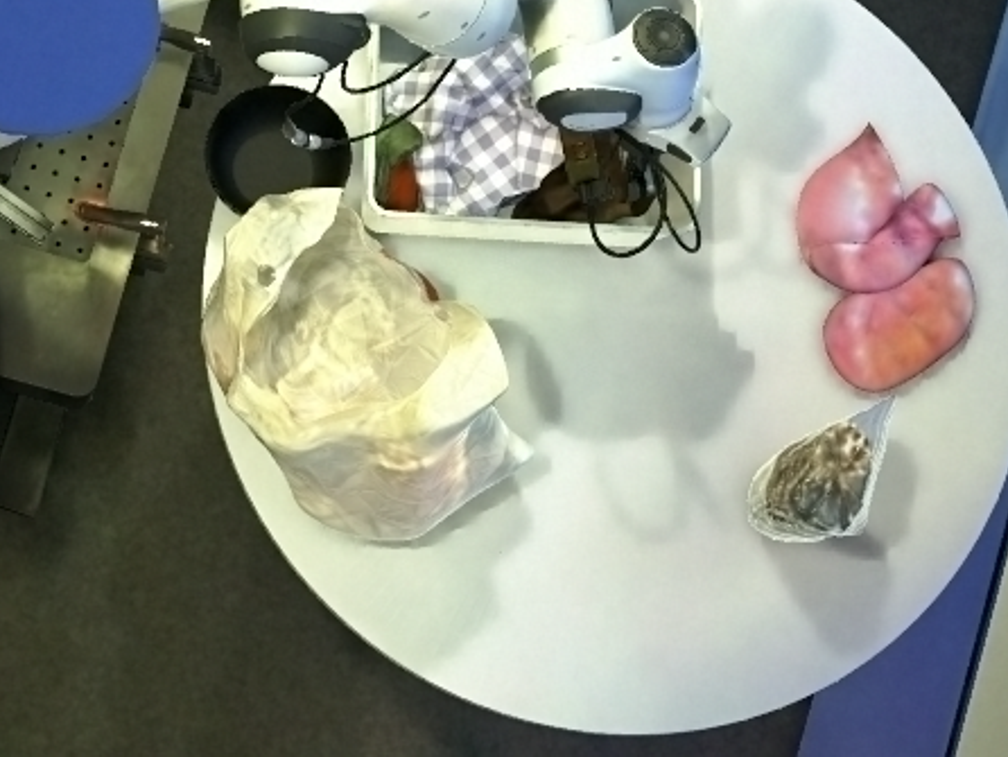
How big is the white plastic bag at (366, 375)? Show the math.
Actual size ~ 40.5 cm
Edge pixels: (250, 210), (458, 506)
Size in pixels = sqrt((458 - 250)**2 + (506 - 210)**2) = 362 px
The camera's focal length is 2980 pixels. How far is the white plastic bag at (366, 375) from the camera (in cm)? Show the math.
Distance = focal length * actual size / size in pixels = 2980 * 40.5 / 362 = 333.4 cm
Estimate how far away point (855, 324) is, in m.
3.552
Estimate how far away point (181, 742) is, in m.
3.993
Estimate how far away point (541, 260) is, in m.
3.509
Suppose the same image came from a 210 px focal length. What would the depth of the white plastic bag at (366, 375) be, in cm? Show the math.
Distance = focal length * actual size / size in pixels = 210 * 40.5 / 362 = 23.5 cm
